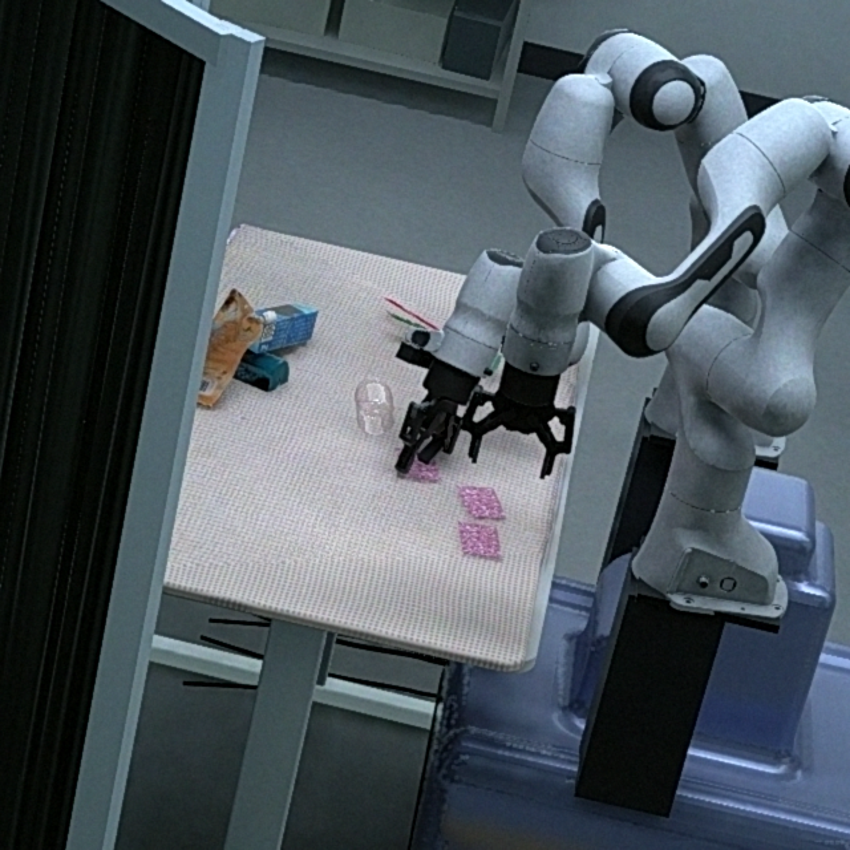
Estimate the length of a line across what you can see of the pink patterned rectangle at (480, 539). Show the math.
Actual size ≈ 5.7 cm
Opposite edges: (459, 536), (499, 542)
Size in the image = √((499 - 459)² + (542 - 536)²) = 40 px
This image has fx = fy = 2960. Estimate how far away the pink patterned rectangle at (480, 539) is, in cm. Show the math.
Depth = focal length × actual size / size in the image = 2960 × 5.7 / 40 = 421.8 cm
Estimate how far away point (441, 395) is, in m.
4.267
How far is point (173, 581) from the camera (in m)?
3.909
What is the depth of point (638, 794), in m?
4.270
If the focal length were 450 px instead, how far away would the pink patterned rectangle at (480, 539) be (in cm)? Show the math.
Depth = focal length × actual size / size in the image = 450 × 5.7 / 40 = 64.1 cm
